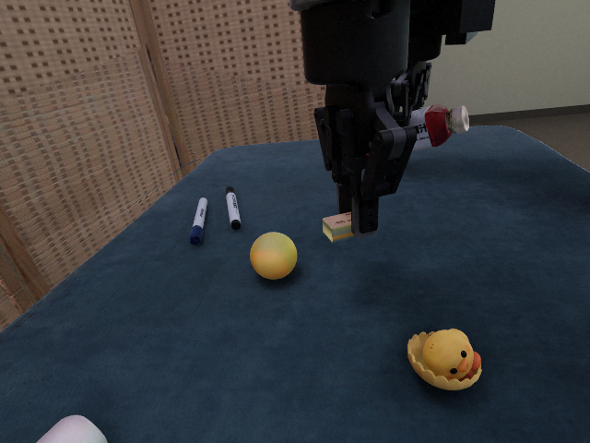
Operator: How far is it from the rectangular block at (333, 228) over to the white marker at (232, 215)? [inches] Roughly is fine.
Robot: 9 inches
Operator: What's the 3D distance the smooth yellow ovoid at (273, 257) to pixel (31, 104)? [inches] Roughly is fine.
Robot: 25 inches
Operator: Which is further off, the white marker at (232, 215) or pixel (1, 63)?
Robot: pixel (1, 63)
Operator: Estimate the distance from the camera to the yellow scalloped dome at (452, 385). [inches] Roughly is fine.
Robot: 9 inches
Operator: Compute the depth of the smooth yellow ovoid at (273, 257) in camera coordinates. [inches] Roughly is fine.
Robot: 14 inches
